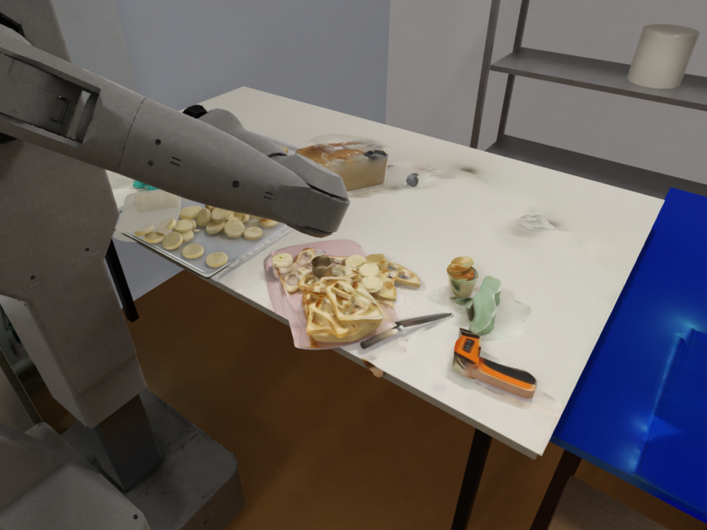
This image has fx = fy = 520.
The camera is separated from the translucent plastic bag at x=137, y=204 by 143.3 cm.
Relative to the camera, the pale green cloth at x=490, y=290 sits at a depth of 114.8 cm.
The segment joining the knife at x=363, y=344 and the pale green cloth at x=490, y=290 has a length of 31.4 cm.
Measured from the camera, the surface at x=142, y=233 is 137.6 cm away.
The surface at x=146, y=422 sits 132.3 cm from the camera.
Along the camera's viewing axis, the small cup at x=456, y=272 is 118.3 cm out.
